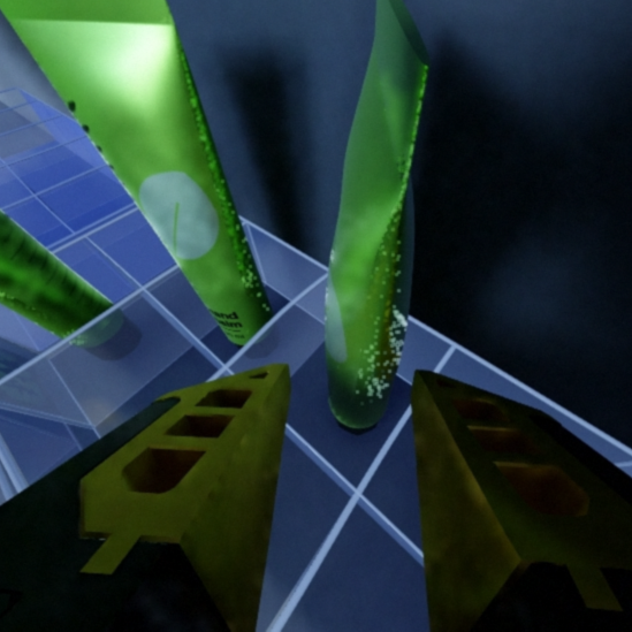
What planar nudge makes the fingers point straight at the spot at pixel 302,212, in inches? Number only. Positive means right and up. Answer: -0.9, +1.7
Say whether the spot at pixel 457,287 is less than 2.4 inches from the pincer tips. Yes or no? Answer: yes
How far does the hand need to go straight ahead to be even with the spot at pixel 302,212, in inches? Number only. Answer: 2.1
